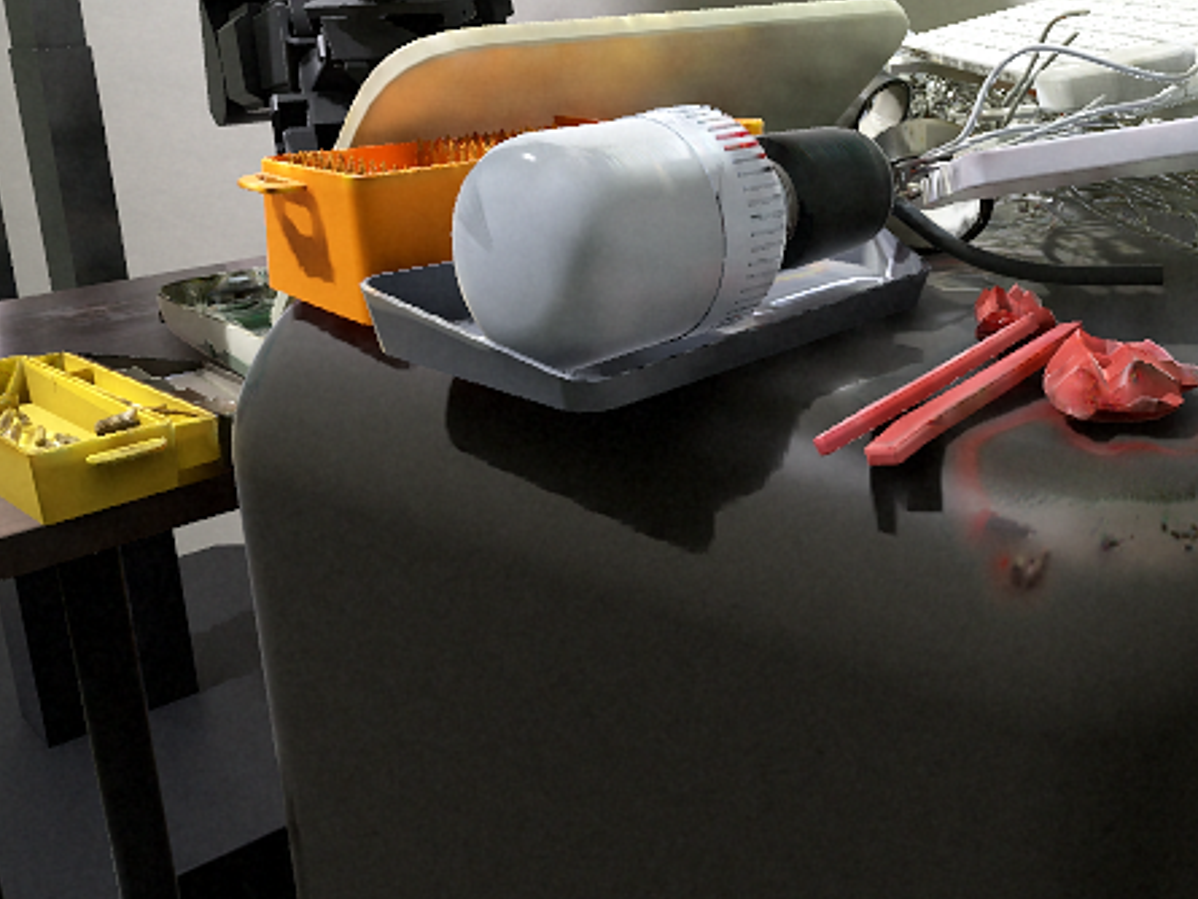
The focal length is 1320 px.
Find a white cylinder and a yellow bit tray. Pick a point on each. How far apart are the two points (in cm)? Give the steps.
White cylinder: pixel (663, 248), depth ≈ 30.6 cm
Yellow bit tray: pixel (103, 464), depth ≈ 46.2 cm
Difference in the image plane ≈ 20.0 cm
Depth difference = 46.2 - 30.6 = 15.6 cm
Straight-line distance = √(difference in the image plane² + depth difference²) = √(20.0² + 15.6²) = 25.4 cm
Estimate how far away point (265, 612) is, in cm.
45.7
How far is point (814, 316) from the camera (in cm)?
35.2
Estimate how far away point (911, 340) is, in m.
0.354
